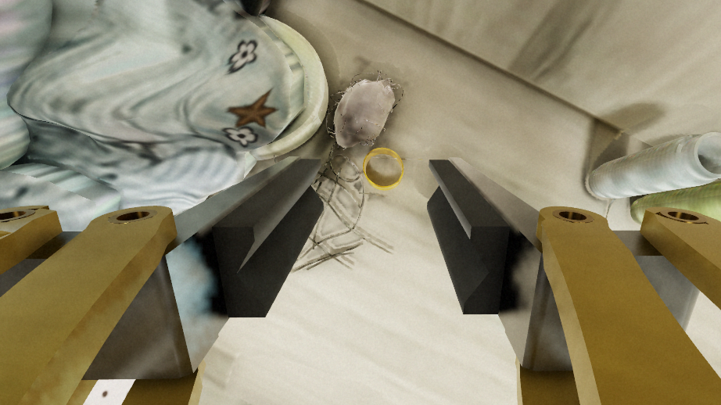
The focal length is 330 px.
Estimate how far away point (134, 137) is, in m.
0.116
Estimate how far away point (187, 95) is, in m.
0.116
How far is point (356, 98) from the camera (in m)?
0.144
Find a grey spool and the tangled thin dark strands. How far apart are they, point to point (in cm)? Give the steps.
Grey spool: at (681, 168), depth: about 10.8 cm
Tangled thin dark strands: at (336, 255), depth: about 14.8 cm
Difference in the image plane: about 12.5 cm
Depth difference = 14.8 - 10.8 = 4.0 cm
Straight-line distance = sqrt(difference in the image plane^2 + depth difference^2) = sqrt(12.5^2 + 4.0^2) = 13.1 cm
